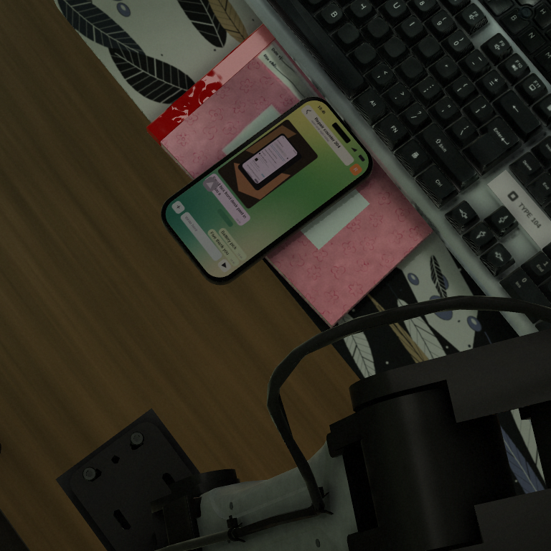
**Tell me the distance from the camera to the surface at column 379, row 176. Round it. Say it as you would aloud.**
One hundred nine centimetres.

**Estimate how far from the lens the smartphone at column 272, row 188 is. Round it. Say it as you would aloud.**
One hundred eight centimetres.

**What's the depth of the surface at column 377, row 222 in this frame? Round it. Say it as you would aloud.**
One hundred eight centimetres.

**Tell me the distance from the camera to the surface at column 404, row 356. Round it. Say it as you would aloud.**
One hundred seven centimetres.

